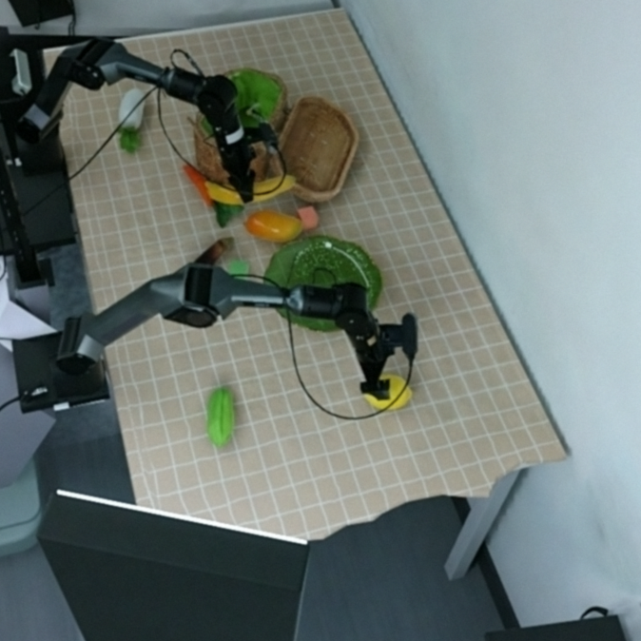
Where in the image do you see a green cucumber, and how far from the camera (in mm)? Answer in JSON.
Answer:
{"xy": [218, 416], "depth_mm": 1741}

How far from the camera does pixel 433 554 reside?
246.0 cm

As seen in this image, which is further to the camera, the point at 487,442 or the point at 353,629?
the point at 353,629

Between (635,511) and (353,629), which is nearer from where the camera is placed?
(635,511)

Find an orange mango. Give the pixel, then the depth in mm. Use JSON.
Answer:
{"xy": [267, 224], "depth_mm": 2005}

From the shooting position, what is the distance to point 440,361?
190.2cm

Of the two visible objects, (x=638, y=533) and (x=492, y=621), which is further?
(x=492, y=621)

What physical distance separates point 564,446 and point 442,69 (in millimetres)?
832

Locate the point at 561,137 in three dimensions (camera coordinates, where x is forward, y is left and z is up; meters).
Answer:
(1.607, -0.410, 0.312)

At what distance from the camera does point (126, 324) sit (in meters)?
1.620

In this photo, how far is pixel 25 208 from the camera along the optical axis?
2044 mm

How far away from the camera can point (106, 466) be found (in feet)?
8.331

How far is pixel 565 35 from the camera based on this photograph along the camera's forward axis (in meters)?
1.526

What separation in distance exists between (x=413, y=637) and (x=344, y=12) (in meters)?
1.613

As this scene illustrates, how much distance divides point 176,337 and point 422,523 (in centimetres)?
96.7

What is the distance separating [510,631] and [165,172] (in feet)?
3.978

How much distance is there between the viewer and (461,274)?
2032 millimetres

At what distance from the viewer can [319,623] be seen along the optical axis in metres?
2.341

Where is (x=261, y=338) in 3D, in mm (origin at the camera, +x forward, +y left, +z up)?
(1906, 119, -35)
